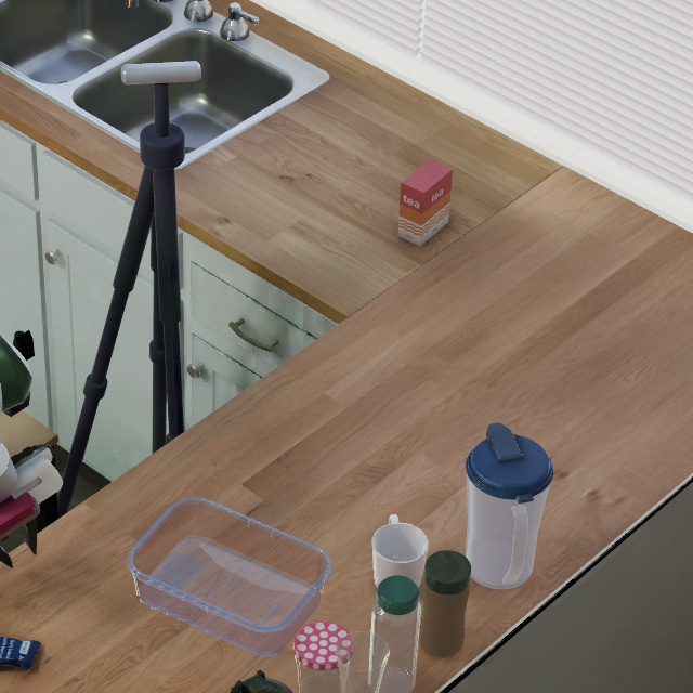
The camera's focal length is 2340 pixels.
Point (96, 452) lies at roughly four hundred seventy-nine centimetres from the camera.
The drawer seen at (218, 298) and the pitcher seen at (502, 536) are one hundred one centimetres apart.
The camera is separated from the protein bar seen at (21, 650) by three hundred thirty-six centimetres.
